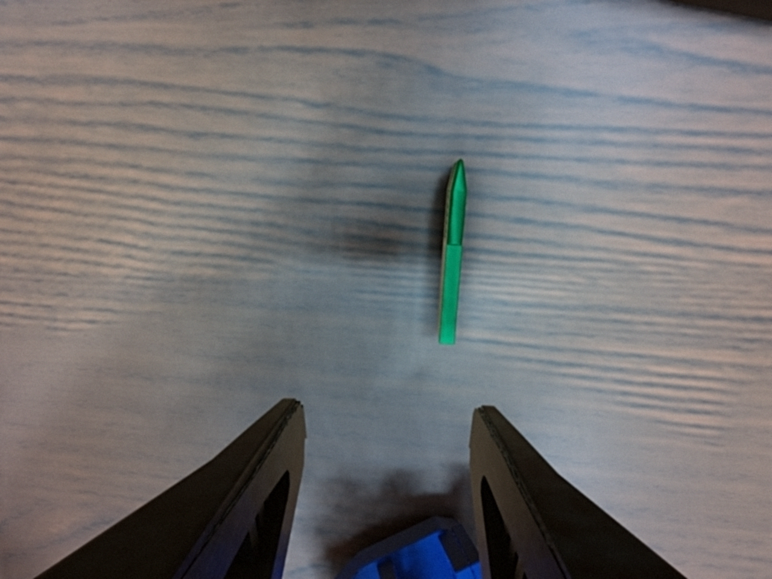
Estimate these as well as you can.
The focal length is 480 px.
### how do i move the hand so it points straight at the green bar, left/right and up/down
Adjust 15 millimeters right and 11 millimeters up.

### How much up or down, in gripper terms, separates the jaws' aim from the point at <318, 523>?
A correction of 79 millimeters down.

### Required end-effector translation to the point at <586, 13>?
Shift 50 millimeters right, 76 millimeters up and 72 millimeters forward.

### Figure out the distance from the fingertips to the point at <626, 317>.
Something like 85 millimeters.

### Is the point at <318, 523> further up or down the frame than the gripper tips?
In the frame, the point at <318, 523> appears further down.

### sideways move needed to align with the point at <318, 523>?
25 millimeters left, approximately.

